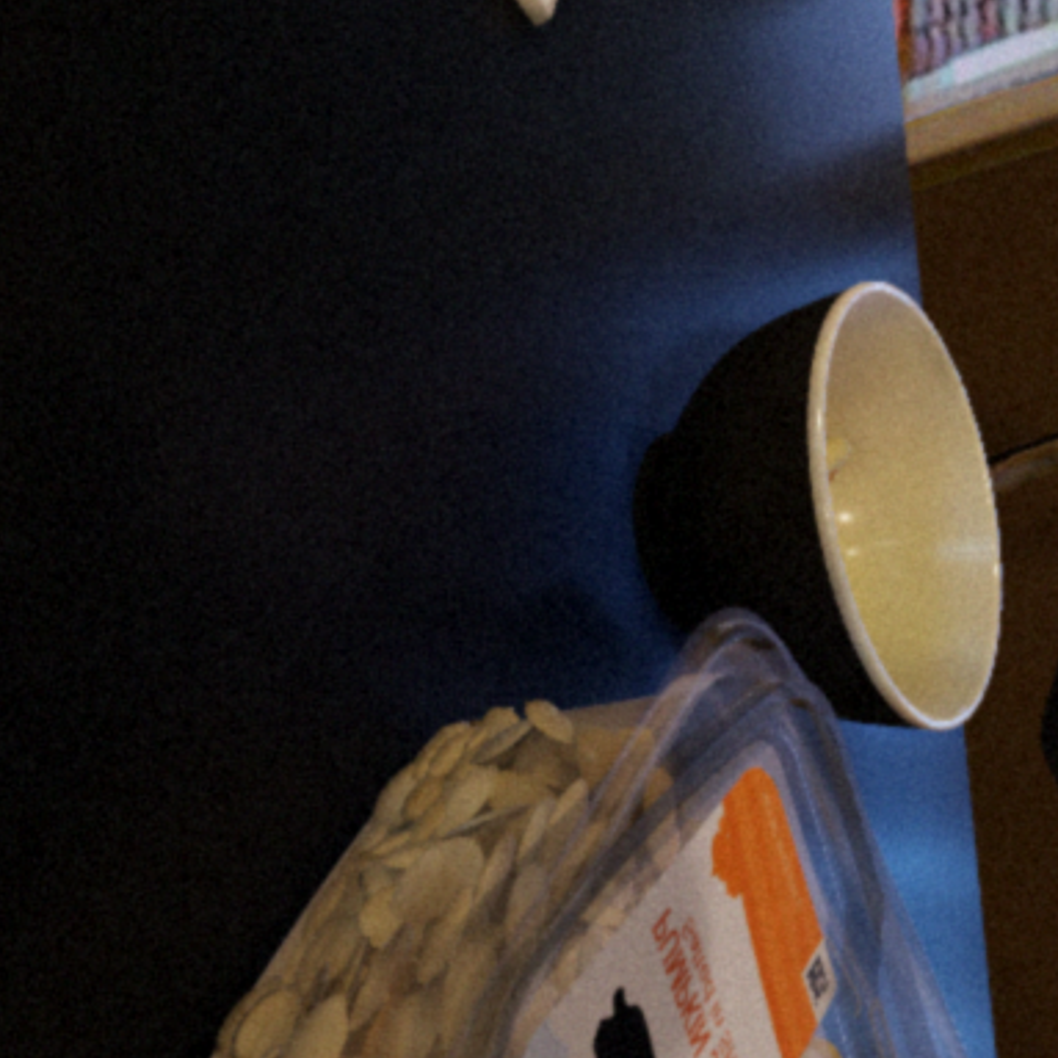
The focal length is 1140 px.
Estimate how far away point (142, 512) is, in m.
0.198
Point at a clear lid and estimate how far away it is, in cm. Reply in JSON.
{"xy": [697, 901], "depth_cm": 18.6}
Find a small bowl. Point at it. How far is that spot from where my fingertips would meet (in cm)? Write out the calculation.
Where the fingertips would meet: pixel (410, 690), depth ≈ 7.7 cm
Small bowl: pixel (912, 620), depth ≈ 32.1 cm
Ahead = object depth - fingertip depth = 32.1 - 7.7 = 24.4 cm
Right of the fingertips ≈ 14.6 cm
Down from the fingertips ≈ 2.2 cm
Total distance = √(ahead² + right² + down²) = √(24.4² + 14.6² + 2.2²) = 28.5 cm
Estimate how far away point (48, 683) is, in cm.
18.1
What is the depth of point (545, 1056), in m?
0.154
